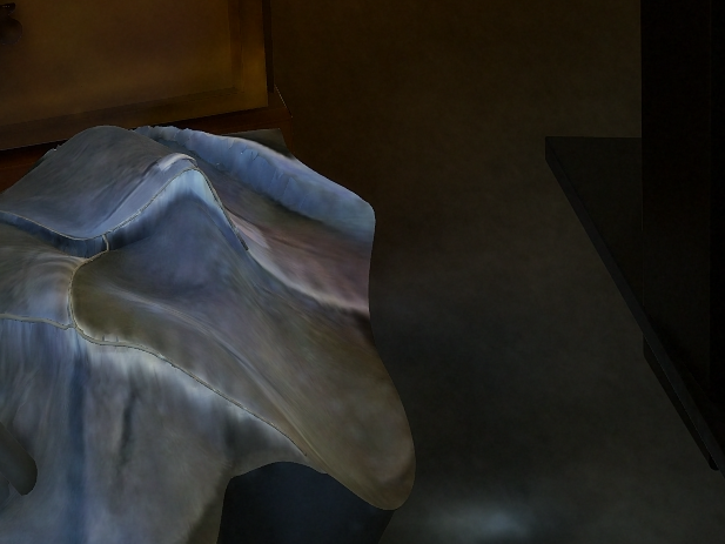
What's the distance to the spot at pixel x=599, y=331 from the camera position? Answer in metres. 2.15 meters
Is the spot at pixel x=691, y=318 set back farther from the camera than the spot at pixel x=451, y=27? no
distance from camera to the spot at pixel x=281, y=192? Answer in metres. 1.96 meters
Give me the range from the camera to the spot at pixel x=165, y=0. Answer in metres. 2.04 meters
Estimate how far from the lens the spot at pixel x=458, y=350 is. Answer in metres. 2.14 meters
